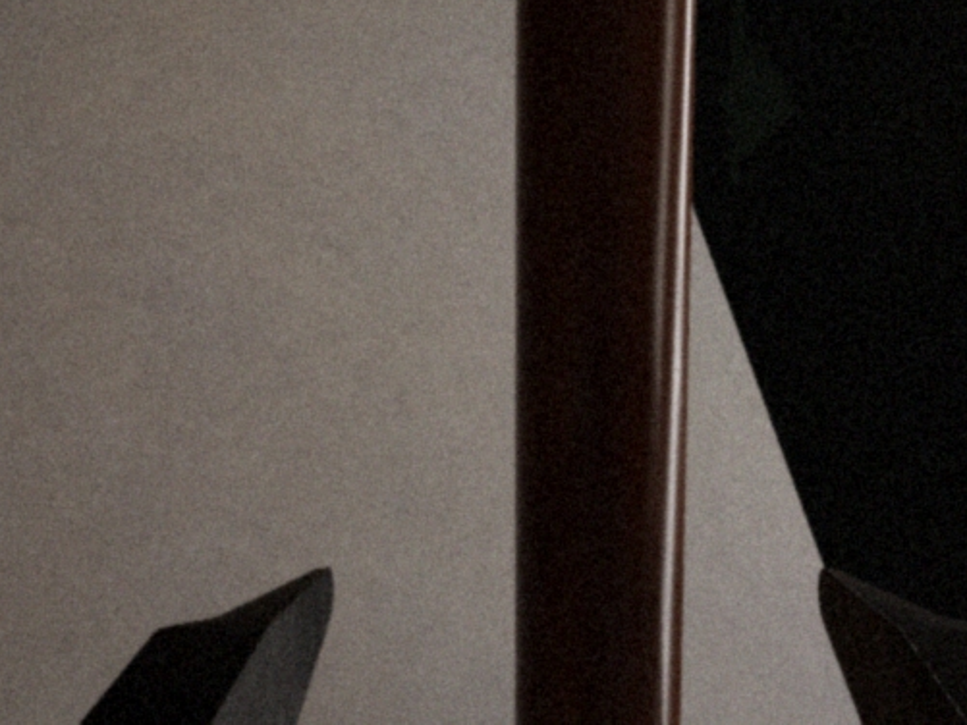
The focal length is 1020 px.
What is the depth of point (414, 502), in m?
1.186
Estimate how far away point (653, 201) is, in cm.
13.4
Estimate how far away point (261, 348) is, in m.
1.219
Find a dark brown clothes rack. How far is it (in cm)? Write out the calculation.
Pixel: (620, 396)
Edge pixels: (515, 262), (690, 262)
Apparent size = 690 - 515 = 175 px
True size ~ 2.4 cm
Depth = focal length * true size / apparent size = 1020 * 2.4 / 175 = 14.0 cm
